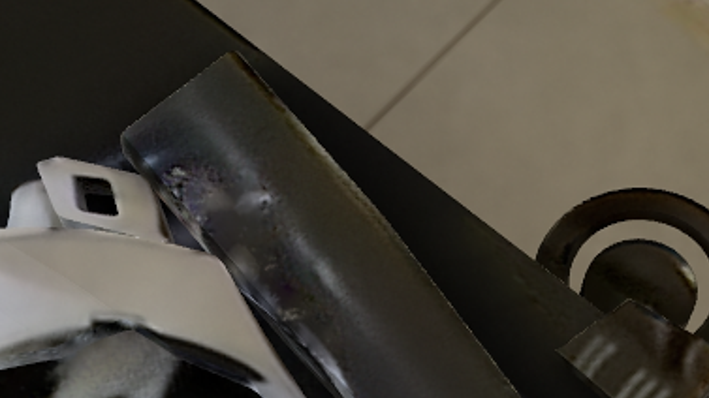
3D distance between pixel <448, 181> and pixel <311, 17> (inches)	7.4
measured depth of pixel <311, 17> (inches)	61.4
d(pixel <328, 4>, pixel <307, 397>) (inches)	41.3
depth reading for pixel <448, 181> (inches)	59.0
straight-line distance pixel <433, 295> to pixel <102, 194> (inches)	4.1
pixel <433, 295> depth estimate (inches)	21.1
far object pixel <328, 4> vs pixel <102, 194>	pixel <328, 4>
